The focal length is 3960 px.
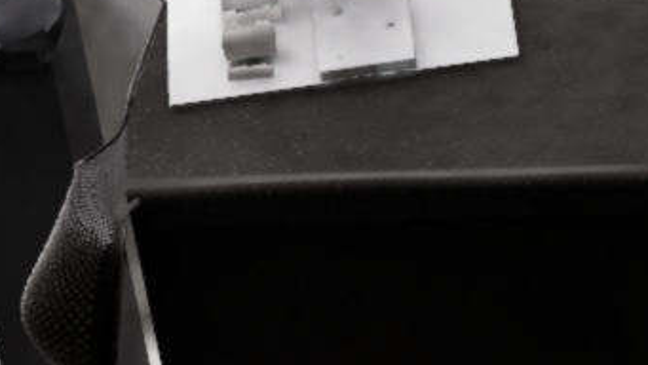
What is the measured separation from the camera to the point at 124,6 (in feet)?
15.379

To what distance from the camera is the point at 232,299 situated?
4224 mm

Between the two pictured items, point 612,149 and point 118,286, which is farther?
point 118,286

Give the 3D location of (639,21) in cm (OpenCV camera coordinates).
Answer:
(34.4, -17.5, 431.1)

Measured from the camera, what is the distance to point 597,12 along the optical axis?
4341 millimetres

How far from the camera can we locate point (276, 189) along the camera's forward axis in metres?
4.141

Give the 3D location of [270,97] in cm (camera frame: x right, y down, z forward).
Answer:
(-5.8, -9.2, 429.4)

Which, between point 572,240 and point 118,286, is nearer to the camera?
point 572,240

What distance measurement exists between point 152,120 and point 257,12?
0.200m

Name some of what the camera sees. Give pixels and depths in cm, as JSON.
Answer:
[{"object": "grey large cylinder", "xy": [253, 44], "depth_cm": 433.3}]

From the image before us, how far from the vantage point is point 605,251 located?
4114 mm

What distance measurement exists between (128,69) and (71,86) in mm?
206

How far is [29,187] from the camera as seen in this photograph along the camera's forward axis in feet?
14.844

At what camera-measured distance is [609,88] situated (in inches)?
165.82

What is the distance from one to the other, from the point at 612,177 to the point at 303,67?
42.6cm

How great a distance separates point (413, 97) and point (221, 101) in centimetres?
21.2

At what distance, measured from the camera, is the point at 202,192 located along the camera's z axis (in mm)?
4157
